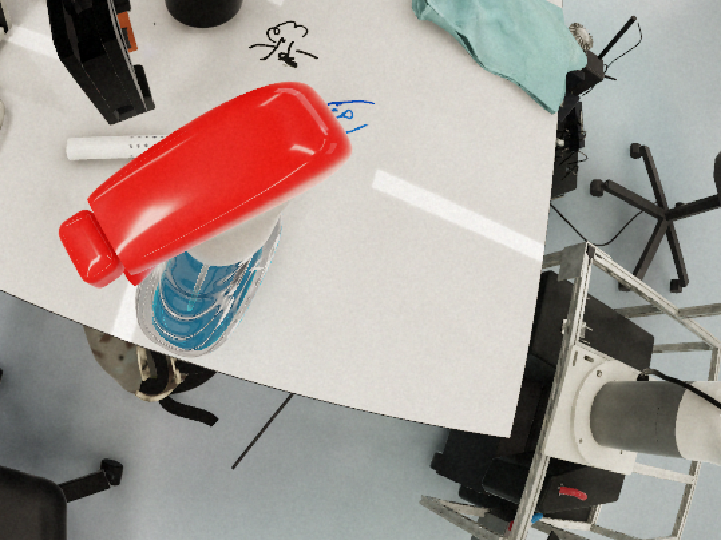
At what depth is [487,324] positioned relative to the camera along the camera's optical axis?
43.6 centimetres

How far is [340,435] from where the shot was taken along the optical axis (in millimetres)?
1156

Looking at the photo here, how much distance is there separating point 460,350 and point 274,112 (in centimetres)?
35.3

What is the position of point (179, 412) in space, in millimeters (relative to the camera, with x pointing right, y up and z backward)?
(-419, -333, -1012)

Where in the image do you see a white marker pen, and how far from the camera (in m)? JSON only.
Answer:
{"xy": [94, 145], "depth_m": 0.320}

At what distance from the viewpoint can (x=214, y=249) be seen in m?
0.133

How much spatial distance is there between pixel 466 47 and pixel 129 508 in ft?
3.830

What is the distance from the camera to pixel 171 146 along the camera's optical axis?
98 millimetres

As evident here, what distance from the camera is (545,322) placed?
873 millimetres

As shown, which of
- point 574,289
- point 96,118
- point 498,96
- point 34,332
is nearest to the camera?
point 96,118

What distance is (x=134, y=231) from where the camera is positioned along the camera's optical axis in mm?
93

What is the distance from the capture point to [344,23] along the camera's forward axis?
432 millimetres

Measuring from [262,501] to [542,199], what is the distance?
0.978 metres

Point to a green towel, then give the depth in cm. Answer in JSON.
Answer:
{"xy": [503, 14], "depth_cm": 47.4}

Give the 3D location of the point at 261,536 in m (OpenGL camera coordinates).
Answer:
(-0.252, -0.673, -1.045)

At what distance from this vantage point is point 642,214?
5.549 feet

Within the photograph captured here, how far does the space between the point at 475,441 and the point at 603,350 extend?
0.372 metres

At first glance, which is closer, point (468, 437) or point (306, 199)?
point (306, 199)
